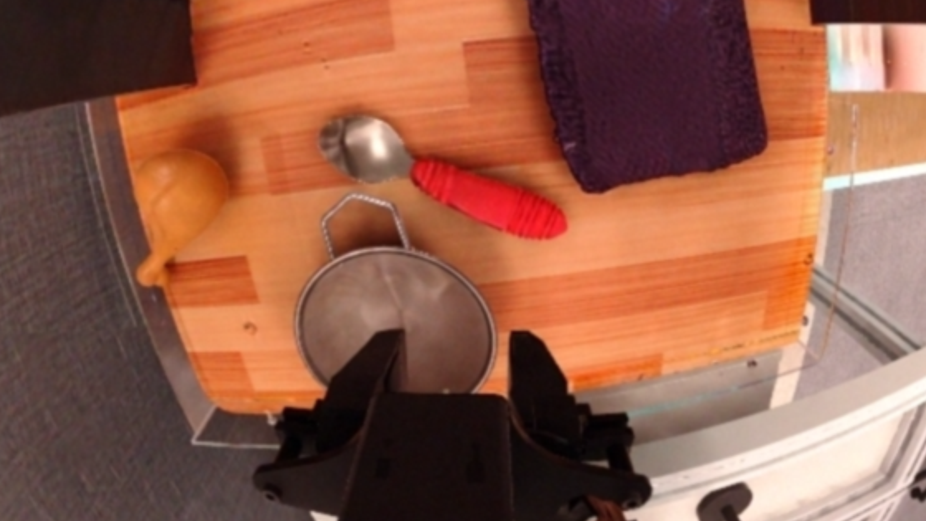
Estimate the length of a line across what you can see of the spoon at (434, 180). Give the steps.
True size ≈ 12.2 cm
Edge pixels: (322, 128), (555, 237)
Apparent size = √((555 - 322)² + (237 - 128)²) = 257 px
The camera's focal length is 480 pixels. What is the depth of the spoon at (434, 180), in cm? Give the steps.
Depth = focal length · true size / apparent size = 480 · 12.2 / 257 = 22.8 cm
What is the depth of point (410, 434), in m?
0.080
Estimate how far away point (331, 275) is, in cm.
22.3
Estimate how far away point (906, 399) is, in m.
0.308
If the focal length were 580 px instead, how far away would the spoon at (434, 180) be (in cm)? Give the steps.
Depth = focal length · true size / apparent size = 580 · 12.2 / 257 = 27.5 cm
